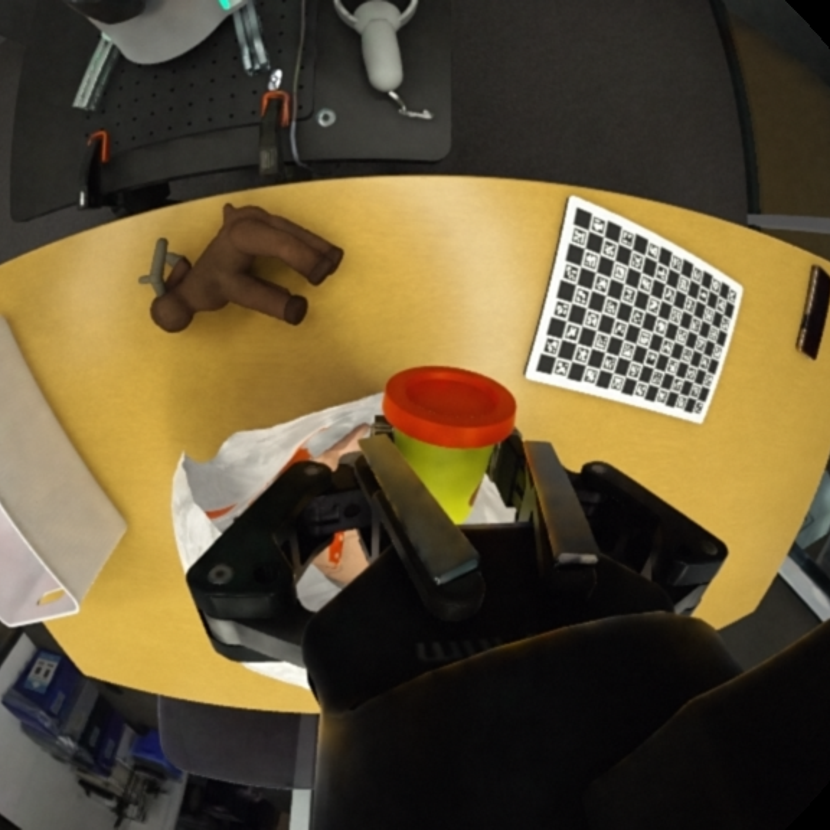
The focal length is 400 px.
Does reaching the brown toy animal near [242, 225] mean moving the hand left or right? With the gripper as reference, the brown toy animal sits to the left.
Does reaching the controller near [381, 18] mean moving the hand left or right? With the gripper as reference, the controller sits to the left.
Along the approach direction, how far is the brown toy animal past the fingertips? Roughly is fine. Measured along the approach axis, the fingertips are short of the brown toy animal by 18 cm.
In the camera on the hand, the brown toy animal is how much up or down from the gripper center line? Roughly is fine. Seen from the wrist camera, the brown toy animal sits off the gripper axis vertically, at 11 cm up.
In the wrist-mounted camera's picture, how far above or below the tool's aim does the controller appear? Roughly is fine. In the gripper's frame, the controller sits relative to its pointing line, up or down, at 35 cm up.
